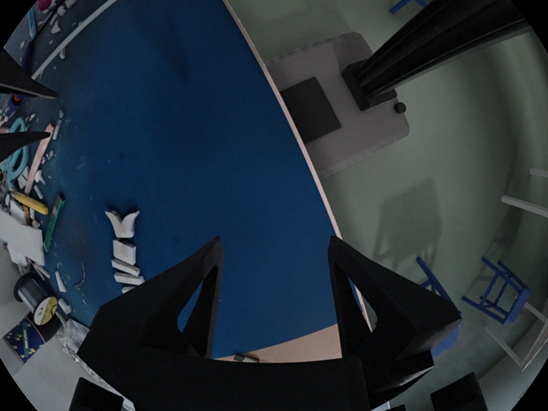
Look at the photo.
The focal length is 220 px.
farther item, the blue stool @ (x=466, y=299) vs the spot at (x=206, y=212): the blue stool @ (x=466, y=299)
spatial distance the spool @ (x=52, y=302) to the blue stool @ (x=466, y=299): 208 centimetres
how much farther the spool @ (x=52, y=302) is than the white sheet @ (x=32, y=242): 3 centimetres
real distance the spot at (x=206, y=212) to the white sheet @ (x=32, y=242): 30 centimetres
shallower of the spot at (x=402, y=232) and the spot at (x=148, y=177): the spot at (x=148, y=177)
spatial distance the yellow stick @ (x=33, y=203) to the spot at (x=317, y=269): 37 centimetres
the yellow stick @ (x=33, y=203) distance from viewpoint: 16 centimetres
